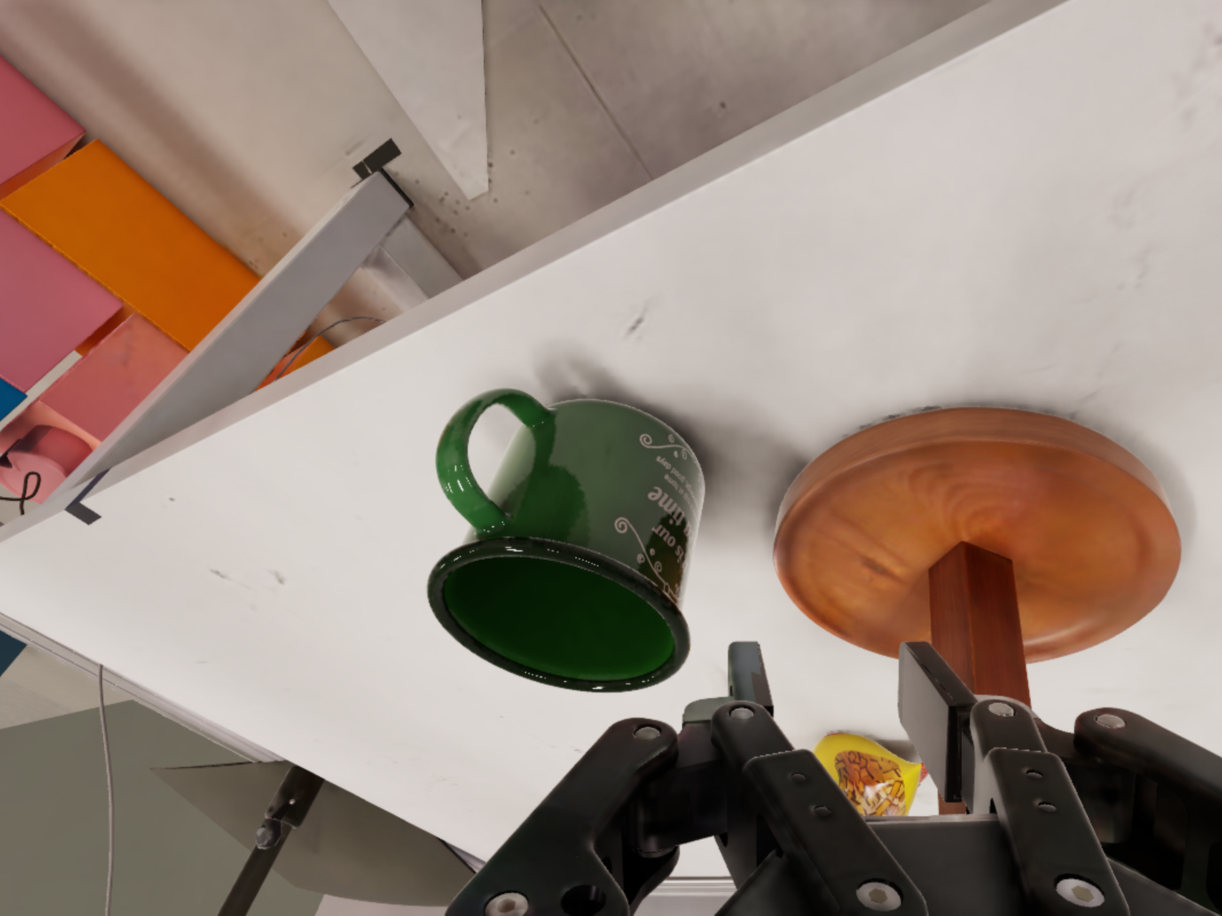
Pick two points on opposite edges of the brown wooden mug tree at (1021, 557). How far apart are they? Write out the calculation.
Real size ≈ 14.7 cm
Opposite edges: (804, 468), (1151, 610)
Size in the image = √((1151 - 804)² + (610 - 468)²) = 375 px
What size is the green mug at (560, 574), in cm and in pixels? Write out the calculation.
Real size ≈ 11.0 cm
Opposite edges: (551, 685), (576, 399)
Size in the image = √((576 - 551)² + (685 - 399)²) = 287 px
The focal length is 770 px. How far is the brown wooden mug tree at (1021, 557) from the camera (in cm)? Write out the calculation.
Depth = focal length · real size / size in the image = 770 · 14.7 / 375 = 30.2 cm
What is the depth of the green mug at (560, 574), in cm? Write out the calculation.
Depth = focal length · real size / size in the image = 770 · 11.0 / 287 = 29.5 cm
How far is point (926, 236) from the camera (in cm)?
22.3
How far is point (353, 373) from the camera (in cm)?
30.3
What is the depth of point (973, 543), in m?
0.291
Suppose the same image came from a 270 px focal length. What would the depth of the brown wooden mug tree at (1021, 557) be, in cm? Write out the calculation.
Depth = focal length · real size / size in the image = 270 · 14.7 / 375 = 10.6 cm
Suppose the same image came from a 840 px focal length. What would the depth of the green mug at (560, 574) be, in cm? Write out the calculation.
Depth = focal length · real size / size in the image = 840 · 11.0 / 287 = 32.2 cm
